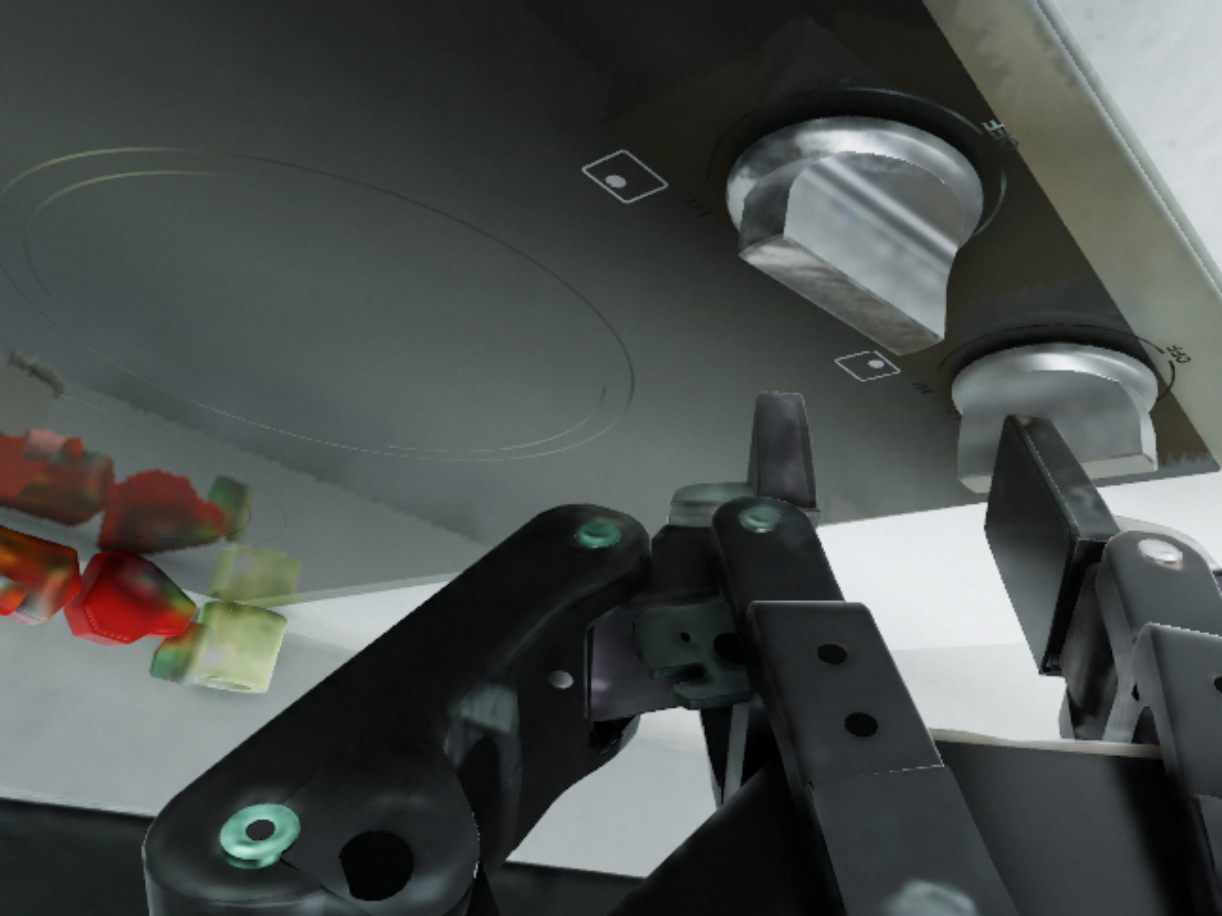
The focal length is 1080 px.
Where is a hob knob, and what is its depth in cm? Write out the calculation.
Position in the image: (903, 227)
Endpoints: (808, 299), (915, 127)
Apparent span = sqrt((915 - 808)^2 + (299 - 127)^2) = 203 px
Physical span: about 3.0 cm
Depth = focal length * physical span / apparent span = 1080 * 3.0 / 203 = 16.0 cm
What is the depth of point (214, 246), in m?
0.221
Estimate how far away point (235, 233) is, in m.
0.215
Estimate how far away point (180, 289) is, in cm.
24.0
